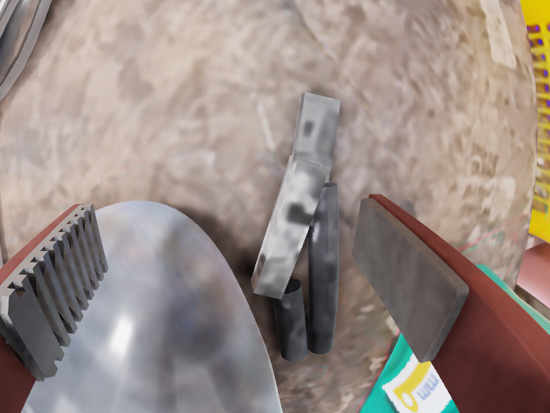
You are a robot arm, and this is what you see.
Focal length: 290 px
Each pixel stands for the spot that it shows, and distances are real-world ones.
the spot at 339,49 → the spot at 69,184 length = 17.3 centimeters.
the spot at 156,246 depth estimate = 10.9 centimeters.
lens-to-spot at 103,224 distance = 11.2 centimeters.
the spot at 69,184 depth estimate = 13.8 centimeters.
